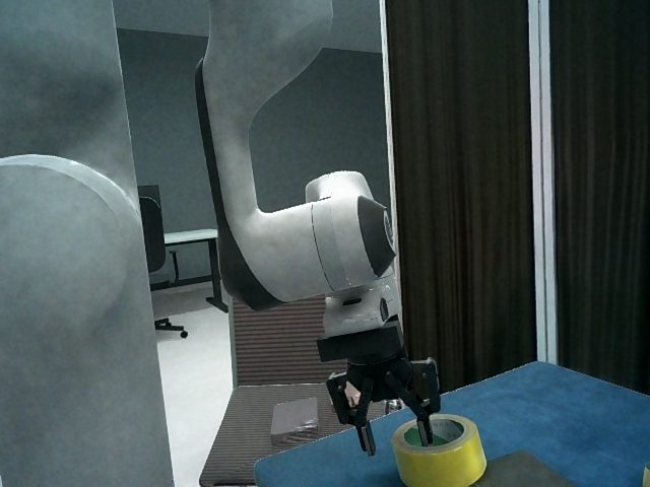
Work out how far the grey box @ (x=304, y=424) is from the camera's viewpoint.

118.6cm

Work out how far the point at (x=508, y=421) is from the camera's viewpoint.

69.4cm

Work out how far the point at (x=55, y=384) is from the camera's viewpoint.

26.7cm

Work out how far the point at (x=544, y=4) is from the camera's viewpoint.

89.1cm

Work out how far the point at (x=386, y=476) is from the camera's viewpoint.

58.7cm

Work out how far the point at (x=406, y=227) is from the camera's viewpoint.

142.9cm

At what distance from the camera does the point at (x=454, y=125) appear?

116.4cm

From where this photo was taken, how far away is the point at (x=384, y=306)?

51.8cm

